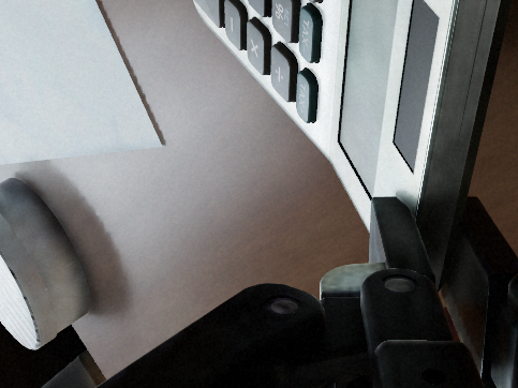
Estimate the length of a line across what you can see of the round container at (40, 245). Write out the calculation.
Actual span ≈ 10.2 cm
Opposite edges: (2, 181), (82, 316)
Span in the image = √((82 − 2)² + (316 − 181)²) = 157 px
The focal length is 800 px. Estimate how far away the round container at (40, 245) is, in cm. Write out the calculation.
Distance = focal length × actual span / span in the image = 800 × 10.2 / 157 = 52.0 cm
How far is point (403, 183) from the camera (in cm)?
16.0
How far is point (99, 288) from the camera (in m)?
0.499
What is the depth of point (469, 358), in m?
0.097
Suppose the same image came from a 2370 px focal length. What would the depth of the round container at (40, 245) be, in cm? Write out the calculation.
Distance = focal length × actual span / span in the image = 2370 × 10.2 / 157 = 154.0 cm
